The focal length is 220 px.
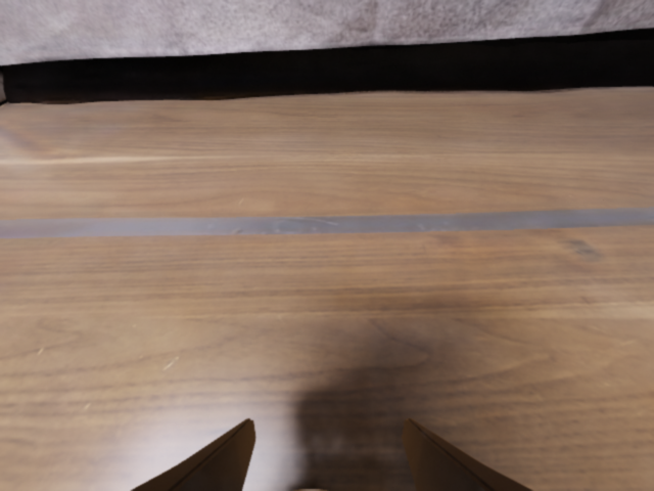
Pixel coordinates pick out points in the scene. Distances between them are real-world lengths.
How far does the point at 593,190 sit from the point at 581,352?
0.17 m

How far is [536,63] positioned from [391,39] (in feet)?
0.78

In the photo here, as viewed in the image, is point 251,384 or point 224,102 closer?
point 251,384

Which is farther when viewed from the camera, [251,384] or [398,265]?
[398,265]

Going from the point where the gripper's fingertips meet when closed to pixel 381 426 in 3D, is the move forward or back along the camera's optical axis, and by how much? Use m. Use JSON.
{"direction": "forward", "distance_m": 0.025}

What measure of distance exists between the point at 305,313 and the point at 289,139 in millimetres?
208

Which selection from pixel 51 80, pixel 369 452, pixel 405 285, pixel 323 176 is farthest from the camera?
pixel 51 80

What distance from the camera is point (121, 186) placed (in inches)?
8.47

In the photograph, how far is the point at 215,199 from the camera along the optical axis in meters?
0.20

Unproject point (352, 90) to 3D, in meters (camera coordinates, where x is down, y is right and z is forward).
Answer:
(-0.233, 0.038, 0.326)

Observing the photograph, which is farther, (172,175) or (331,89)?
(331,89)

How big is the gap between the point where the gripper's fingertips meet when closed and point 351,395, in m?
0.04

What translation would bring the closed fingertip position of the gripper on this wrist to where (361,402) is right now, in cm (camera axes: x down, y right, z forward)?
(1.2, 1.8, 3.1)

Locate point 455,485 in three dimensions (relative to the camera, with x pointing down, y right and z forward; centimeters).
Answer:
(5.8, 3.1, 5.3)

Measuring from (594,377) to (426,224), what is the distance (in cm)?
12.9

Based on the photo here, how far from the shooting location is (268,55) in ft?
1.02

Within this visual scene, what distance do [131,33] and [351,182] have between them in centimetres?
29.6

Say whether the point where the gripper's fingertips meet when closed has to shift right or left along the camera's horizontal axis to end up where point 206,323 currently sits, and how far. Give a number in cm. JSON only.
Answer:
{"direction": "left", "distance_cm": 7.9}

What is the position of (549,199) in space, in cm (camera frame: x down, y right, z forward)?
(-4.2, 20.4, 19.9)

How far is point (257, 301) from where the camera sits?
149 mm

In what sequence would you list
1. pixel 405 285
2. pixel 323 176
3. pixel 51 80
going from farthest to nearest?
pixel 51 80
pixel 323 176
pixel 405 285

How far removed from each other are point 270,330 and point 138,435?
0.08m

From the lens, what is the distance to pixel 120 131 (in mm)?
272

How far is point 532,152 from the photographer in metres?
0.24

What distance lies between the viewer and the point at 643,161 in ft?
0.75

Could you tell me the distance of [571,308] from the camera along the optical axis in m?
0.14

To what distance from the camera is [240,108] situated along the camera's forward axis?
0.990ft
